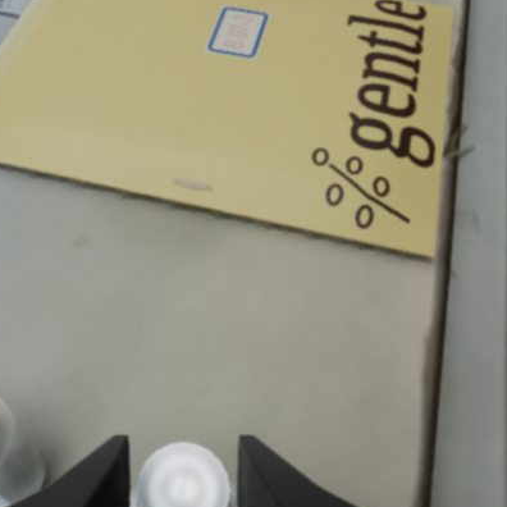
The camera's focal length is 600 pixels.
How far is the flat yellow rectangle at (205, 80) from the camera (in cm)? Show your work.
Real size ≈ 19.6 cm
Edges: (6, 37), (444, 132)
Size in pixels = √((444 - 6)² + (132 - 37)²) = 448 px
Distance = focal length · real size / size in pixels = 600 · 19.6 / 448 = 26.2 cm
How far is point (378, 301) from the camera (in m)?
0.206
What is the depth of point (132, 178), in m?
0.230
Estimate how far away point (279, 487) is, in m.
0.079
